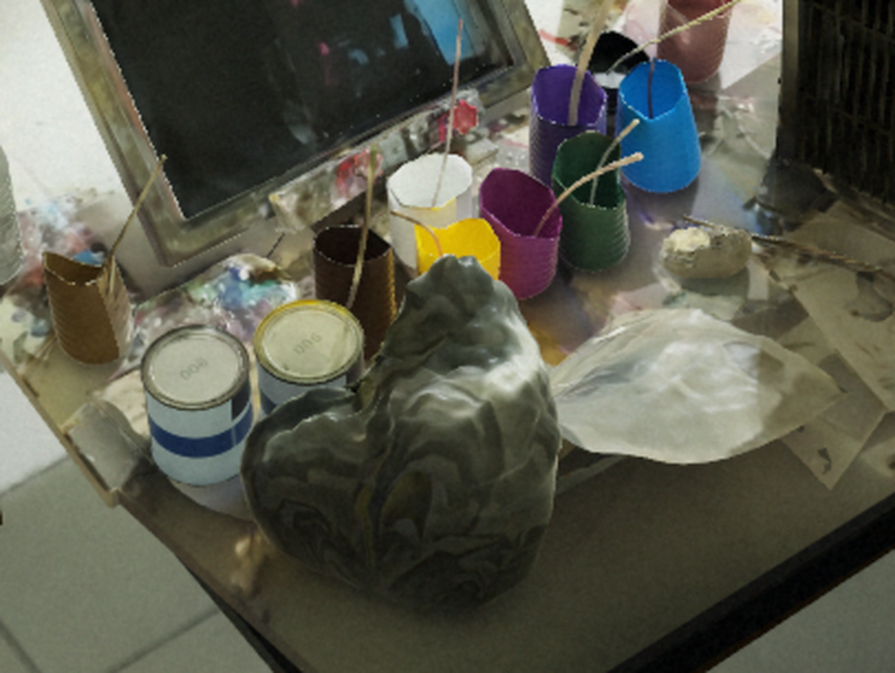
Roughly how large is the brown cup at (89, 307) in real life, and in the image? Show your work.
Actual span: about 9.7 cm
Edges: (81, 262), (101, 364)
Span in pixels = sqrt((101 - 81)^2 + (364 - 262)^2) = 104 px
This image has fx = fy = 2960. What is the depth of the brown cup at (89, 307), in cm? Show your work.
Depth = focal length * actual span / span in pixels = 2960 * 9.7 / 104 = 276.1 cm
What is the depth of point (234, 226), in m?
2.847
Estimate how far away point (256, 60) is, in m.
2.889
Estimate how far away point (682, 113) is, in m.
2.831
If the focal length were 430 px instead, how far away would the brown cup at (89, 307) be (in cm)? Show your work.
Depth = focal length * actual span / span in pixels = 430 * 9.7 / 104 = 40.1 cm
